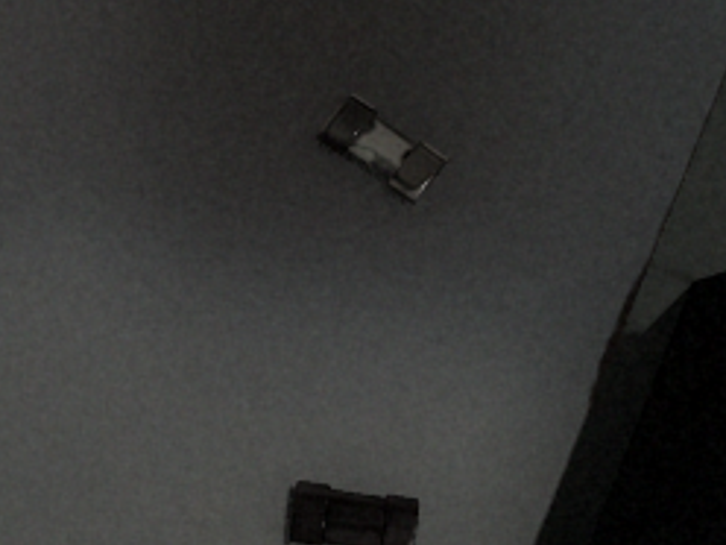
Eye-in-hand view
<question>Which is the more faraway one, the dark strap link near column 390, row 531 or the point at column 625, row 455?</question>
<answer>The point at column 625, row 455, by depth.</answer>
<question>Which is the more faraway one, the point at column 335, row 139 or the point at column 709, row 397?</question>
<answer>The point at column 709, row 397, by depth.</answer>
<question>Which is the more faraway one, the point at column 642, row 426 or the point at column 393, row 540?</question>
<answer>The point at column 642, row 426, by depth.</answer>
<question>Which is the more faraway one, the point at column 721, row 112 or the point at column 402, row 136?</question>
<answer>The point at column 721, row 112, by depth.</answer>
<question>I'm wondering how far the point at column 709, row 397 is from the dark strap link near column 390, row 531.</question>
<answer>Straight line: 58.9 centimeters.</answer>
<question>Could you tell me how far apart the point at column 335, row 139 and the point at column 402, row 136 really are?</question>
<answer>They're about 1.2 centimeters apart.</answer>
